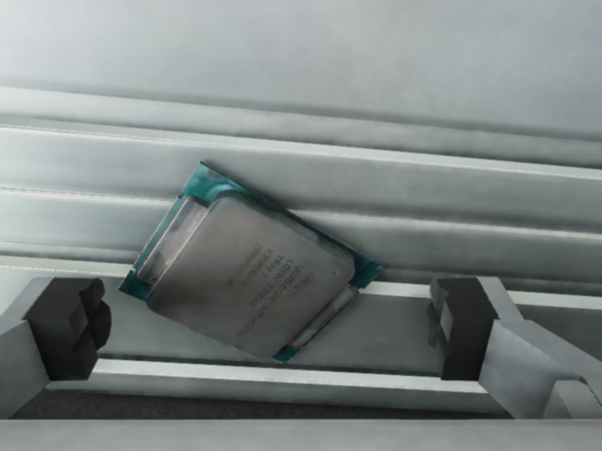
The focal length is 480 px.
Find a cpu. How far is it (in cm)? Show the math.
Position in the image: (191, 272)
Edges: (158, 225), (328, 322)
Apparent size = √((328 − 158)² + (322 − 225)²) = 196 px
True size ≈ 5.1 cm
Depth = focal length × true size ÷ apparent size = 480 × 5.1 ÷ 196 = 12.5 cm
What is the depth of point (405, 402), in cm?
15.8
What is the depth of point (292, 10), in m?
0.088
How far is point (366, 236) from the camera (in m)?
0.118
